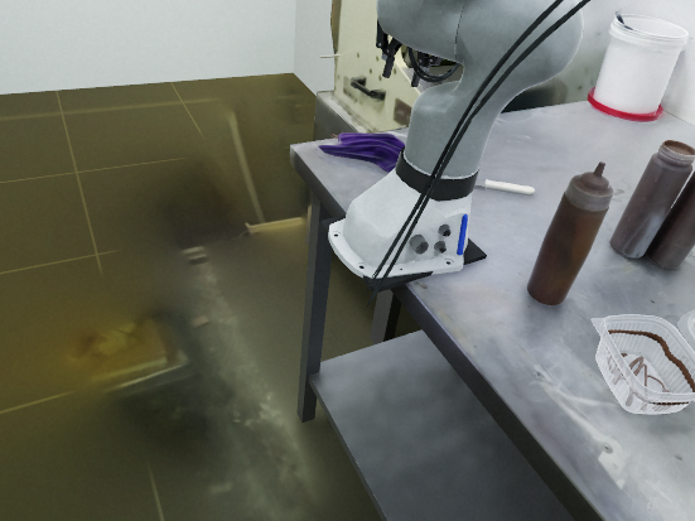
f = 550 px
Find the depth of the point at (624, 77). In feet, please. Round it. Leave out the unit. 4
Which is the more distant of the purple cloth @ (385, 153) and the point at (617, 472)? purple cloth @ (385, 153)
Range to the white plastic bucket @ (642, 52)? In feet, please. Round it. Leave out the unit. 4
